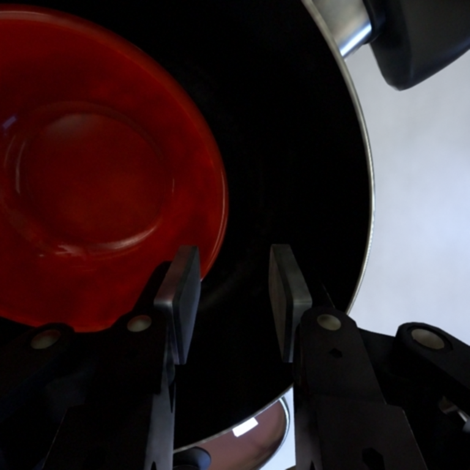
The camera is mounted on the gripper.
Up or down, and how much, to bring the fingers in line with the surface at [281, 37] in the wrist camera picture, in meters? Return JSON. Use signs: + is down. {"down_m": -0.080}
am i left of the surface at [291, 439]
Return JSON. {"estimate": true}
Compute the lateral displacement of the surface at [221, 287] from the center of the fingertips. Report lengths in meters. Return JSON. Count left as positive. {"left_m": 0.011}
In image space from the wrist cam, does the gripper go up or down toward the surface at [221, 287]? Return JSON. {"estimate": "down"}
